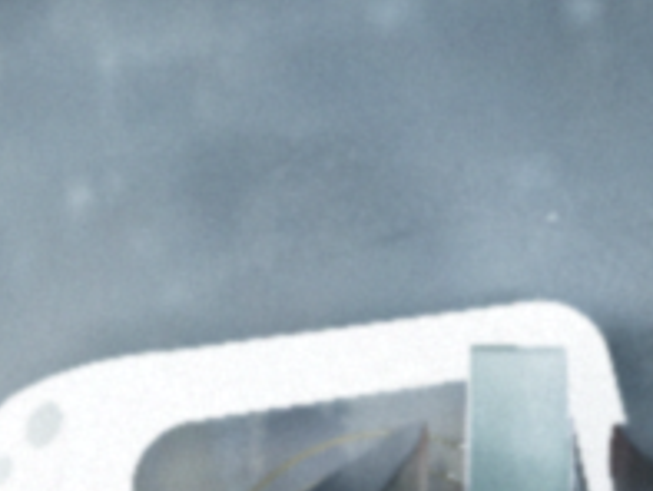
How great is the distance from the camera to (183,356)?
16.1cm

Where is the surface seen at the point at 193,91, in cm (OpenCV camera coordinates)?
(-4.4, -5.8, 26.2)

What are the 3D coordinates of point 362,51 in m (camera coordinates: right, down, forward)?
(0.023, -0.080, 0.255)

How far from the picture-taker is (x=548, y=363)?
0.095 metres

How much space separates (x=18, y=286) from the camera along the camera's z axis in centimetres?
23.1

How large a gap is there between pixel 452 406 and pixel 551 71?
0.539 feet

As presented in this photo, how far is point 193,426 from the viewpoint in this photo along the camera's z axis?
14.9cm

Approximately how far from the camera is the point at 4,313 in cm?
22.6

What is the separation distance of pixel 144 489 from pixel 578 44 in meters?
0.233

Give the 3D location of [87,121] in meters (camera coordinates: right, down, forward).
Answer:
(-0.082, -0.043, 0.265)

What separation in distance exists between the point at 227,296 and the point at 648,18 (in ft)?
0.714

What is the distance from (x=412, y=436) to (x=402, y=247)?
0.116m

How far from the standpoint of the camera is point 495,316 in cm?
14.2

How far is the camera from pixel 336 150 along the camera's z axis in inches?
9.08

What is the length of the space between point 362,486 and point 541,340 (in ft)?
0.275

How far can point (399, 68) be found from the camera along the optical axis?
9.68 inches

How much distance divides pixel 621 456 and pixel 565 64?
0.636 ft

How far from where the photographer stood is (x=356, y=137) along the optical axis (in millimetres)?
232
